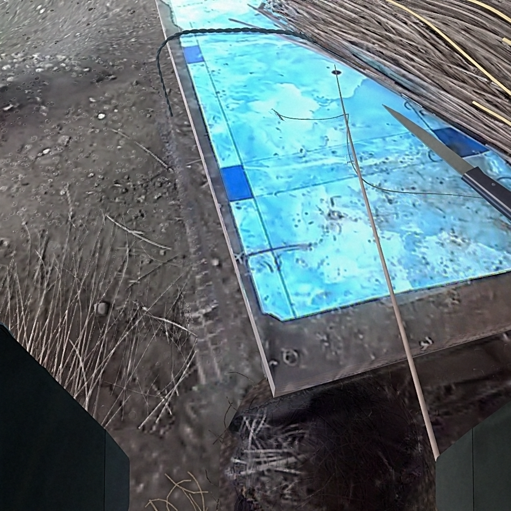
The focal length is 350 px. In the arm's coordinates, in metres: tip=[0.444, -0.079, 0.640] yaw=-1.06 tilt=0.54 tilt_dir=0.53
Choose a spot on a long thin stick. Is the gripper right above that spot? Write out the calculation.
Long thin stick: at (433, 442)
Spot straight below the gripper: (263, 487)
Offset right in the image: about 0.105 m
Offset up in the image: about 0.019 m
Image right, in the arm's axes = (cos(yaw), sin(yaw)) = (cos(-1.06), sin(-1.06)) = (0.489, -0.872)
Image up, in the arm's axes = (-sin(yaw), cos(yaw)) = (0.872, 0.489)
Move = offset right * image right + offset up * image up = 0.105 * (0.489, -0.872) + 0.019 * (0.872, 0.489) = (0.068, -0.082) m
Goal = tip + move = (0.444, -0.079) + (0.068, -0.082) = (0.512, -0.161) m
Distance to move = sqrt(0.068^2 + (-0.082)^2) = 0.107 m
Lined up (within 0.02 m)? 0.107 >= 0.02, so no
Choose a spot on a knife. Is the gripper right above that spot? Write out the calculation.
Knife: at (481, 186)
Spot straight below the gripper: (263, 487)
Offset right in the image: about 0.204 m
Offset up in the image: about 0.233 m
Image right, in the arm's axes = (cos(yaw), sin(yaw)) = (cos(-1.06), sin(-1.06)) = (0.489, -0.872)
Image up, in the arm's axes = (-sin(yaw), cos(yaw)) = (0.872, 0.489)
Move = offset right * image right + offset up * image up = 0.204 * (0.489, -0.872) + 0.233 * (0.872, 0.489) = (0.303, -0.064) m
Goal = tip + move = (0.444, -0.079) + (0.303, -0.064) = (0.747, -0.143) m
Distance to move = sqrt(0.303^2 + (-0.064)^2) = 0.310 m
Lined up (within 0.02 m)? 0.310 >= 0.02, so no
